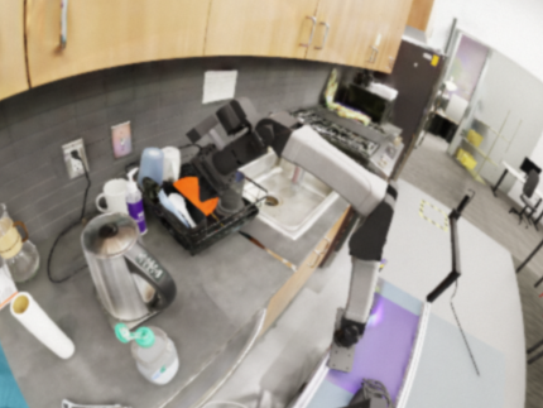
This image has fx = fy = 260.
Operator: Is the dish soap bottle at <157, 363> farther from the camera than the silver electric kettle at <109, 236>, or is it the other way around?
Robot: The silver electric kettle
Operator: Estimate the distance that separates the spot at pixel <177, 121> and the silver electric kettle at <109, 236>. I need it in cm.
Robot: ~59.6cm
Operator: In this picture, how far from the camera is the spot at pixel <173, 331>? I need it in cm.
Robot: ~50.7cm
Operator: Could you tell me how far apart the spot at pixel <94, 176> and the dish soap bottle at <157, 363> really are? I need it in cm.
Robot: ~61.1cm
